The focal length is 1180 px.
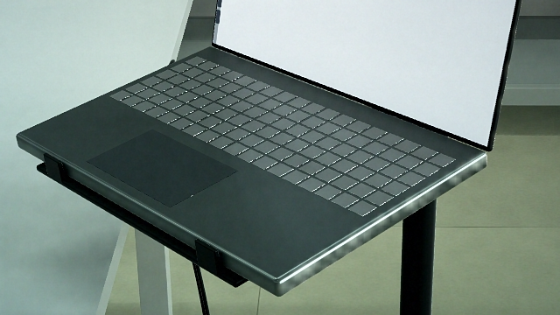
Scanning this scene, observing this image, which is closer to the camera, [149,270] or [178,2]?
[178,2]

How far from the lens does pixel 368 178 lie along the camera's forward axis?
94.4 cm

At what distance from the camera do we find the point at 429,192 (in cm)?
92.4

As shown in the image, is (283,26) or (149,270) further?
(149,270)

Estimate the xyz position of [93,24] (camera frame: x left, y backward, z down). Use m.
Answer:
(0.277, -1.742, -0.198)

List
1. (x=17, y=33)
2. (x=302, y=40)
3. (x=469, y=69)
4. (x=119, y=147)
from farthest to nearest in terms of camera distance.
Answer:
(x=17, y=33), (x=302, y=40), (x=119, y=147), (x=469, y=69)

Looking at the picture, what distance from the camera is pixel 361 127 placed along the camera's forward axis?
1.02m

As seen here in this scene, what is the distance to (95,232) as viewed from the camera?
1155 mm

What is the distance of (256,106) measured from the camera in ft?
3.53

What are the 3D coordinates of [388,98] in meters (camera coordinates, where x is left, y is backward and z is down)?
(-0.096, -1.035, -0.052)

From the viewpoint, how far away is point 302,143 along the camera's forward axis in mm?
1005

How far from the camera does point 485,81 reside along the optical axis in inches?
37.66

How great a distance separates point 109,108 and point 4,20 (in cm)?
72.5

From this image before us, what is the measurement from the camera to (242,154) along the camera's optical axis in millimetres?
999

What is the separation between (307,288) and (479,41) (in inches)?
60.75

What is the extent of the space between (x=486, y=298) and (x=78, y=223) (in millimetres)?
1398

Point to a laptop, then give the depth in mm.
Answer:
(266, 157), 991 mm
